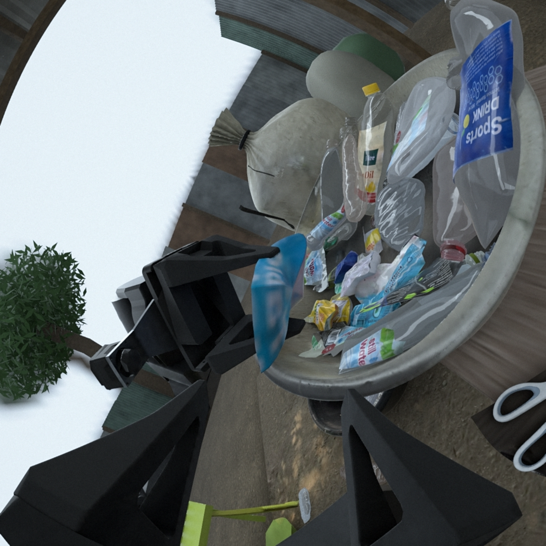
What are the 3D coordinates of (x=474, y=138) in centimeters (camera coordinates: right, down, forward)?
(16.5, -11.0, 16.2)

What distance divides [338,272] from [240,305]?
0.256m

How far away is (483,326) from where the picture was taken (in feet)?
0.717

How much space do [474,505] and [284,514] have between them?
5.217 feet

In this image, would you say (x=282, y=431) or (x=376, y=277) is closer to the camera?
(x=376, y=277)

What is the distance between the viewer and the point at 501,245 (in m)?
0.112

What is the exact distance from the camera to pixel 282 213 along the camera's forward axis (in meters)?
0.795

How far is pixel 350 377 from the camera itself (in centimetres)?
19.4

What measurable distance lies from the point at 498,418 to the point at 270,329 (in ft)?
0.636

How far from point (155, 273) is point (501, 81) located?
310 mm

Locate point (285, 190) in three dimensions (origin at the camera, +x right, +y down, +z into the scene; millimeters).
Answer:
(33, -222, 715)

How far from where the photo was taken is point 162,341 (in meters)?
0.204

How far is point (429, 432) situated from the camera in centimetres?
64.9

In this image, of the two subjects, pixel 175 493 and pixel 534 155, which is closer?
pixel 175 493

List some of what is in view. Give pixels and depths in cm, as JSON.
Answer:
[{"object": "clear bottle", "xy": [355, 210], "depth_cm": 46.4}, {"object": "crumpled whitish scrap", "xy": [363, 270], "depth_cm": 38.7}]

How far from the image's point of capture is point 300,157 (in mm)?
633

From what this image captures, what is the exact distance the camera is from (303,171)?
65.7 cm

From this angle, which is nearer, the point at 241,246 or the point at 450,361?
the point at 241,246
